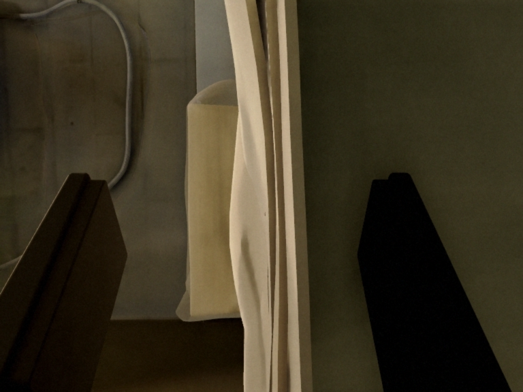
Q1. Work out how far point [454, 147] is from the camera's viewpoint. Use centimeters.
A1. ~12.5 centimetres

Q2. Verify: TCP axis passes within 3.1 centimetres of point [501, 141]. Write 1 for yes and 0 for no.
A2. 0

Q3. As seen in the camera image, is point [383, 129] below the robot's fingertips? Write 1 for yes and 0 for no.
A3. 0

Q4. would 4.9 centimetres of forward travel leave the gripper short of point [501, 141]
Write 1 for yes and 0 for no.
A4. 0

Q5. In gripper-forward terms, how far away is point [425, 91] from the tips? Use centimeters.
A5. ~4.1 centimetres

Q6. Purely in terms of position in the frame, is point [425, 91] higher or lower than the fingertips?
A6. Higher

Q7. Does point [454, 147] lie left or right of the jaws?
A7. Right

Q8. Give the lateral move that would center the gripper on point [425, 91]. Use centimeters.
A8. Right by 4.7 centimetres

